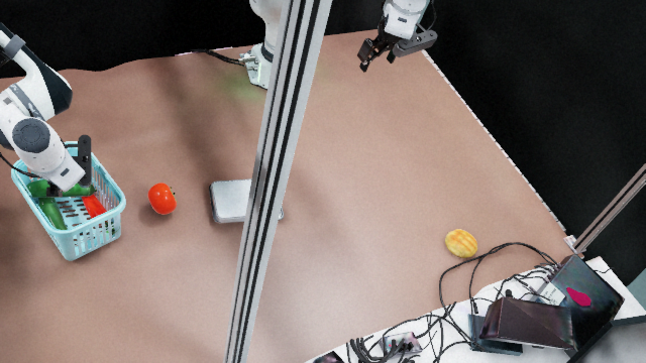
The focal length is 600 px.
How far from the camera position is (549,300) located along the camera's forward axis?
163.1 cm

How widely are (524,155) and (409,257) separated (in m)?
0.66

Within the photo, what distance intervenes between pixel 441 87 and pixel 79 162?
1.43m

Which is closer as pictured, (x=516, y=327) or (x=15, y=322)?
(x=15, y=322)

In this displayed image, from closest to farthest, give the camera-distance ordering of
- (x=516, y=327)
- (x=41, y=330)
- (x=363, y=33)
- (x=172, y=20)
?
(x=41, y=330) → (x=516, y=327) → (x=172, y=20) → (x=363, y=33)

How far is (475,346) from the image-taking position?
1.60 m

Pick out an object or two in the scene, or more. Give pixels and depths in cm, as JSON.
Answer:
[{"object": "blue shopping basket", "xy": [74, 252], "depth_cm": 152.3}, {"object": "tomato", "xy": [165, 199], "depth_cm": 163.5}, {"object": "bread", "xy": [456, 241], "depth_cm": 180.3}]

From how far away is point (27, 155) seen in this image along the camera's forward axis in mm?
1203

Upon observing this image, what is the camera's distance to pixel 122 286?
153.1 cm

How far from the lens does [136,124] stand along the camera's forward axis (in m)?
1.89

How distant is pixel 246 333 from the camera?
125.2 cm

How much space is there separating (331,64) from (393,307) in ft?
3.38

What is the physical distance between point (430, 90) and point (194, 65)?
886mm

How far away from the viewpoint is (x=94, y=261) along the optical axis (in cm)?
156.1

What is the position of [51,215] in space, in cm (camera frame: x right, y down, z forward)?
(-70.7, 8.8, 156.9)

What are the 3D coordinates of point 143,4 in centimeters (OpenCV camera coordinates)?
(-57.9, -57.3, 194.4)

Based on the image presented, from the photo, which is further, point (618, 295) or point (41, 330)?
point (618, 295)

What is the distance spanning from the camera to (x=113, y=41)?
197.6cm
